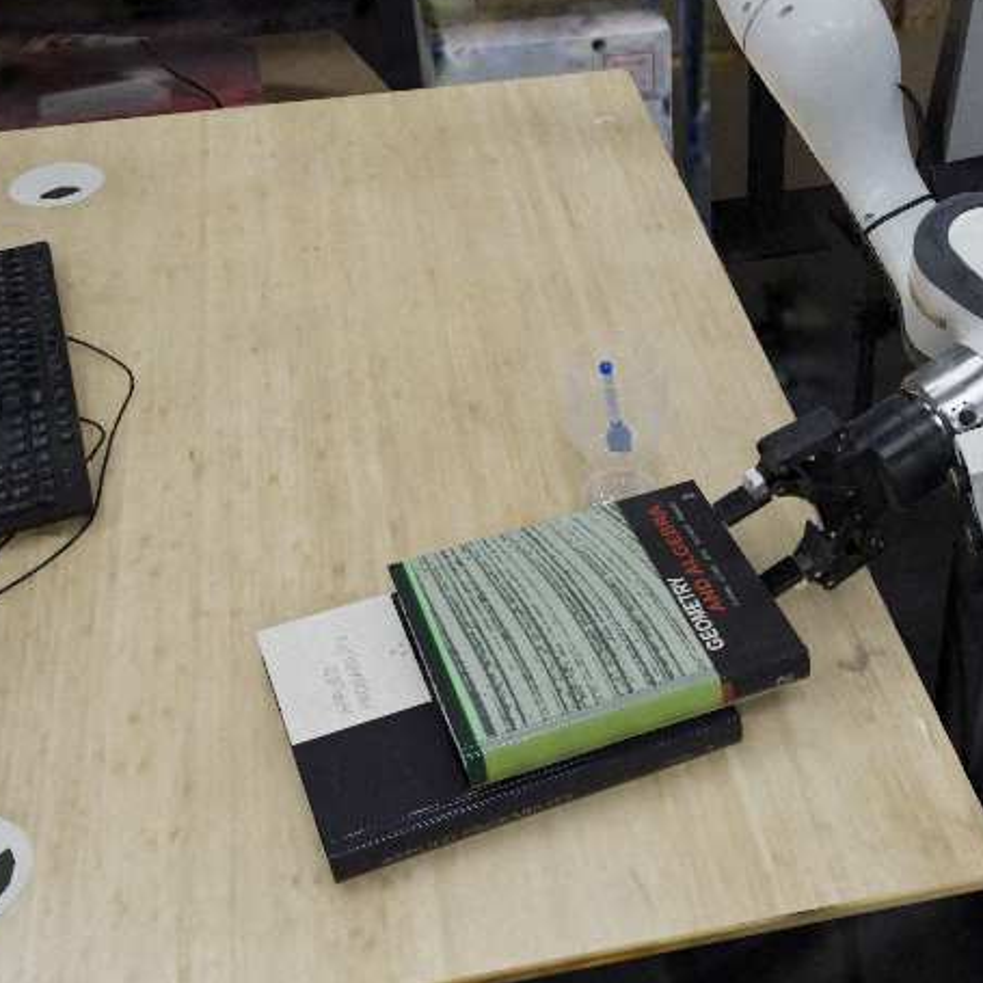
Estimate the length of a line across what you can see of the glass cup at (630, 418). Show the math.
Real span: about 8.3 cm
Opposite edges: (563, 418), (671, 418)
Apparent span = 671 - 563 = 108 px
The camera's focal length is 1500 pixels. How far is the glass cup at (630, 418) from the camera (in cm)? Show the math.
Depth = focal length * real span / apparent span = 1500 * 8.3 / 108 = 115.3 cm
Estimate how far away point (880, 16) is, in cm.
115.4
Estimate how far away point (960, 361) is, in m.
1.051
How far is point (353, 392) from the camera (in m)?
1.343
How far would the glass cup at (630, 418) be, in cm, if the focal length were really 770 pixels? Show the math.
Depth = focal length * real span / apparent span = 770 * 8.3 / 108 = 59.2 cm
